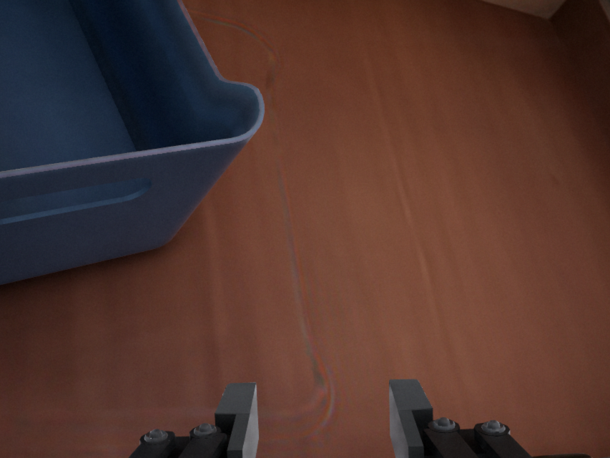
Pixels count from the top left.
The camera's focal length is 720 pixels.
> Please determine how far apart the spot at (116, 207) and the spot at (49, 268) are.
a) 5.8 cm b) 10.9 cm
a
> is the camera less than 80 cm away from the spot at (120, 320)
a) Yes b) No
a
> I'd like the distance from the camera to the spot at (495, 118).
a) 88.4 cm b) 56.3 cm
b
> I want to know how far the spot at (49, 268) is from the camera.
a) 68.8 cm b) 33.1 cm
b
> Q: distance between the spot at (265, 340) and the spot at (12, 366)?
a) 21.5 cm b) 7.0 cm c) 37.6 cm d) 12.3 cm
d
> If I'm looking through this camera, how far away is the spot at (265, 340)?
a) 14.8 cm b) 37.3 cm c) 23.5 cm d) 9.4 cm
b
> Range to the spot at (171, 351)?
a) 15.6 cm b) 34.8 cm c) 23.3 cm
b
